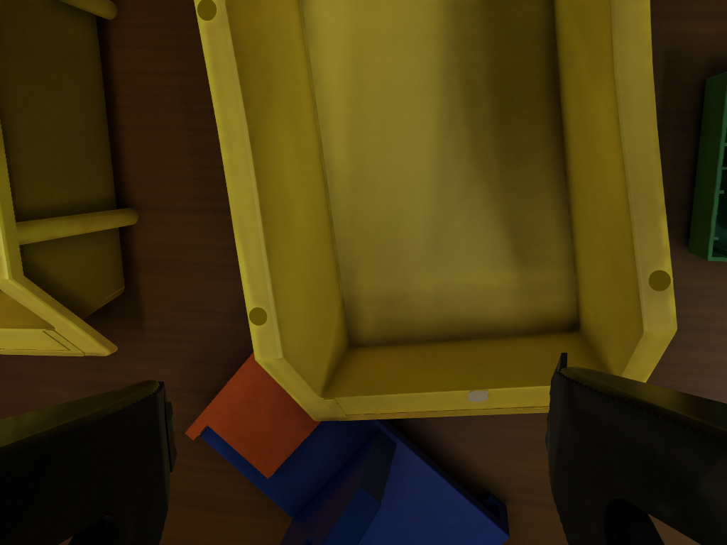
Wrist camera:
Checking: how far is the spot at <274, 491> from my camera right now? approximately 0.25 metres
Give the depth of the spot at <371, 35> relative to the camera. approximately 0.23 metres
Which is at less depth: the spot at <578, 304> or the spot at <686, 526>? the spot at <686, 526>
